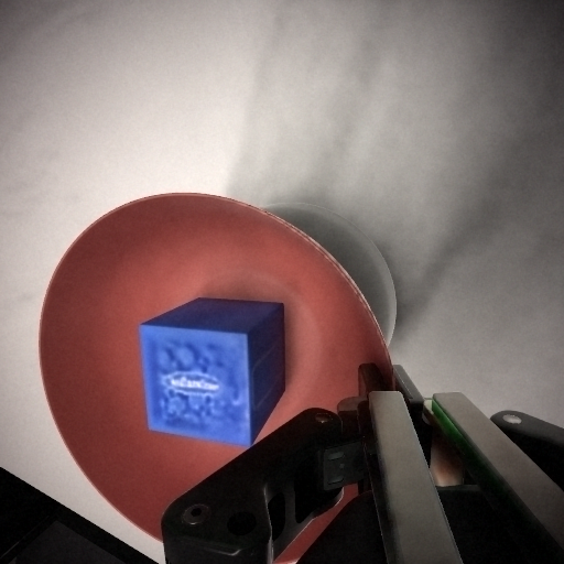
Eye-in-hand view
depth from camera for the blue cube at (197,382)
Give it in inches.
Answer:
6.6
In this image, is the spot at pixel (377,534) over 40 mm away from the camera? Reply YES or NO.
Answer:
YES
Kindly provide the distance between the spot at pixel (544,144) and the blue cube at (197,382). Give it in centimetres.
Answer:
26.0
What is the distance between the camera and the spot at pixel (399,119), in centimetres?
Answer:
26.2
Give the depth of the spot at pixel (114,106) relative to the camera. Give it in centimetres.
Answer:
32.6
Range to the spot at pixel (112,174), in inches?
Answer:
13.3
